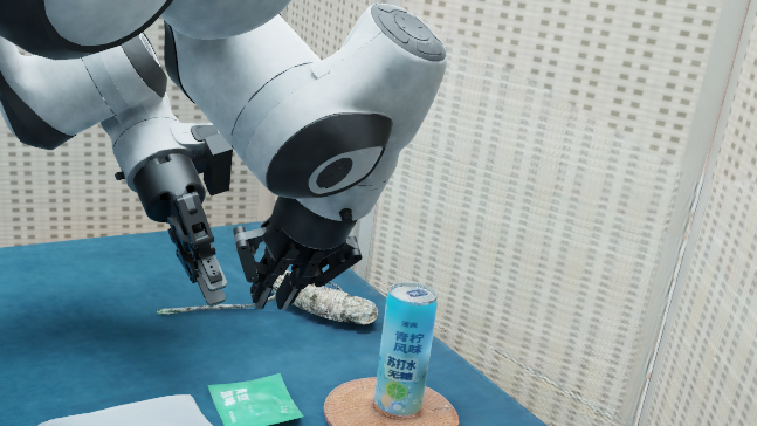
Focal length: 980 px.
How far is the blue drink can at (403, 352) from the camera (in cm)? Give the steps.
True size ≈ 15.4 cm
Edge pixels: (395, 416), (414, 282)
Apparent size = sqrt((414 - 395)^2 + (416 - 282)^2) = 135 px
Depth = focal length * true size / apparent size = 980 * 15.4 / 135 = 111.8 cm
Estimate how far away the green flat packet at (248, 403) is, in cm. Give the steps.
True size ≈ 8.7 cm
Edge pixels: (216, 409), (290, 396)
Apparent size = sqrt((290 - 216)^2 + (409 - 396)^2) = 75 px
Depth = focal length * true size / apparent size = 980 * 8.7 / 75 = 113.7 cm
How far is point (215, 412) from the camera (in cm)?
112.2
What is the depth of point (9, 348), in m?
1.219
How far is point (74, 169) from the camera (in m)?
1.860
